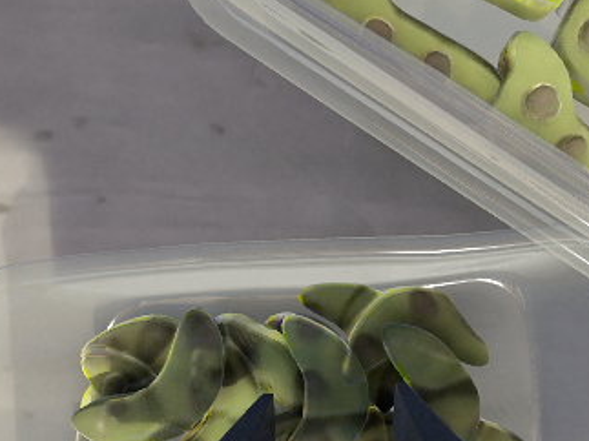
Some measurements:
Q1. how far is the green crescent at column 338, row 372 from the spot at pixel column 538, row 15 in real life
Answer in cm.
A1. 12.1 cm

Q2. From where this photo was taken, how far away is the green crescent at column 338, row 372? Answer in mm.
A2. 112 mm

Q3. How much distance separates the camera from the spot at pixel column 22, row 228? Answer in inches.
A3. 6.1 in

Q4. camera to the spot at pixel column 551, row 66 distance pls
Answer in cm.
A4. 9.1 cm

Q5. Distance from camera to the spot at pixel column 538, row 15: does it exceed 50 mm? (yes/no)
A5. yes

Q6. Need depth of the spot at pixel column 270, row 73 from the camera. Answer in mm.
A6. 146 mm

